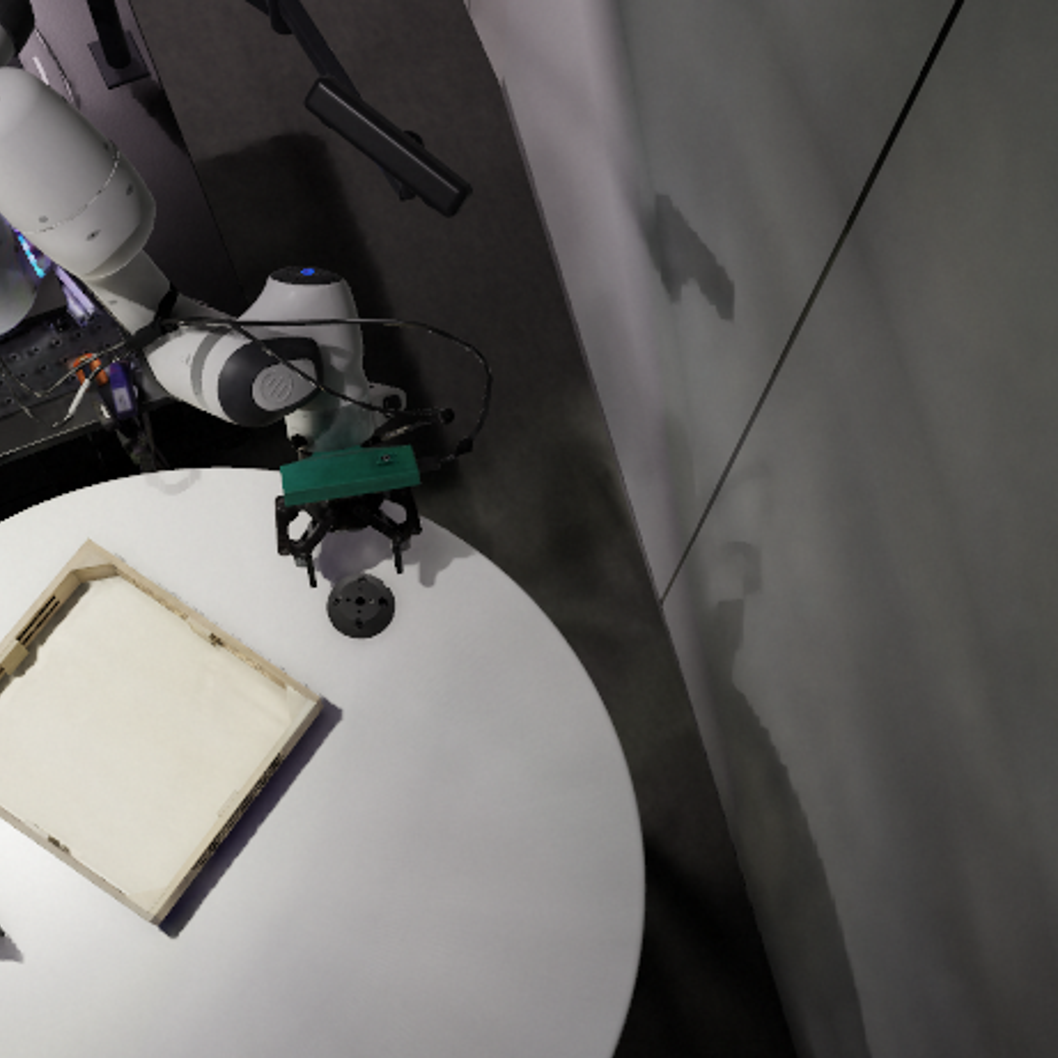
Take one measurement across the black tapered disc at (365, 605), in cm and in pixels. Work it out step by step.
Real size ≈ 7.3 cm
Opposite edges: (326, 605), (394, 605)
Size in pixels = 394 − 326 = 68 px
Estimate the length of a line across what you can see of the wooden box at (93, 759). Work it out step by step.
Real size ≈ 27.8 cm
Opposite edges: (36, 842), (197, 613)
Size in pixels = √((197 − 36)² + (842 − 613)²) = 280 px
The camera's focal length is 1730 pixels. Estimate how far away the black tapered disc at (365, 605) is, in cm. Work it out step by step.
Distance = focal length × real size / size in pixels = 1730 × 7.3 / 68 = 185.7 cm
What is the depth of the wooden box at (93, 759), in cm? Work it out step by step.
Distance = focal length × real size / size in pixels = 1730 × 27.8 / 280 = 171.8 cm
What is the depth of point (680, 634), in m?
2.95
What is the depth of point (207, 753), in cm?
183.3
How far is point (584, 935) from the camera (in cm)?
183.6
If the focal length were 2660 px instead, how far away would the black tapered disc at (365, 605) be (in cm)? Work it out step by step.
Distance = focal length × real size / size in pixels = 2660 × 7.3 / 68 = 285.6 cm
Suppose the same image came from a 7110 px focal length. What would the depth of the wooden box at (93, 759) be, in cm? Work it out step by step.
Distance = focal length × real size / size in pixels = 7110 × 27.8 / 280 = 705.9 cm
